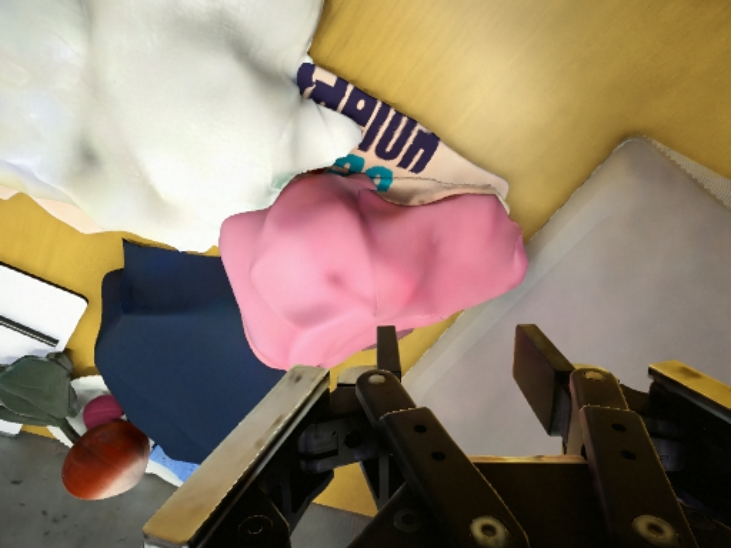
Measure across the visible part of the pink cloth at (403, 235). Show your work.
True size ≈ 21.1 cm
Endpoints: (238, 304), (498, 197)
Size in pixels = sqrt((498 - 238)^2 + (304 - 197)^2) = 281 px
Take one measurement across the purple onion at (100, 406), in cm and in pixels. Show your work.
True size ≈ 3.1 cm
Endpoints: (98, 396), (105, 423)
Size in pixels = sqrt((105 - 98)^2 + (423 - 396)^2) = 28 px
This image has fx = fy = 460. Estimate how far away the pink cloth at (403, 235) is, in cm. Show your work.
Distance from the camera = focal length * true size / size in pixels = 460 * 21.1 / 281 = 34.5 cm
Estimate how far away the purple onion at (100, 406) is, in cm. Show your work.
Distance from the camera = focal length * true size / size in pixels = 460 * 3.1 / 28 = 50.9 cm
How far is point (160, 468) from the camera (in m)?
0.61
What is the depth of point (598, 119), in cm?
33.0
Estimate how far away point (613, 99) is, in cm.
32.1
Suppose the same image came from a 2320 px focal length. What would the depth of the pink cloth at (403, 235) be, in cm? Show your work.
Distance from the camera = focal length * true size / size in pixels = 2320 * 21.1 / 281 = 174.2 cm
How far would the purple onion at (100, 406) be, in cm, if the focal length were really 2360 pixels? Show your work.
Distance from the camera = focal length * true size / size in pixels = 2360 * 3.1 / 28 = 261.3 cm
